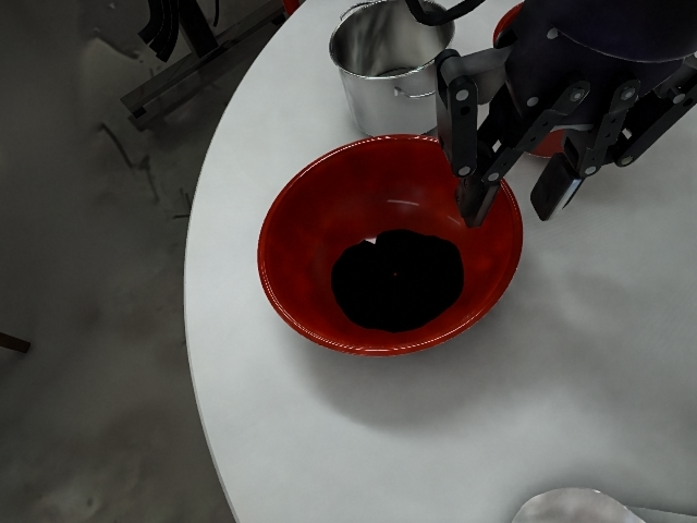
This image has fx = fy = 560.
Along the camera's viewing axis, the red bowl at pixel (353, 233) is 0.4 m out.
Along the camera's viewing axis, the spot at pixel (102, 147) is 1.7 m out.
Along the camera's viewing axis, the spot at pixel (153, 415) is 1.2 m out.
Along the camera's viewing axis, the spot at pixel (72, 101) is 1.9 m out.
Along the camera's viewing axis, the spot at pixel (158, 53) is 1.5 m out.
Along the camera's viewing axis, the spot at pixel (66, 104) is 1.9 m out.
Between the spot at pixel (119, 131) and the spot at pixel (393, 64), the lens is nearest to the spot at pixel (393, 64).
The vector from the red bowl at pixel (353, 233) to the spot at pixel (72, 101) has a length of 1.8 m.
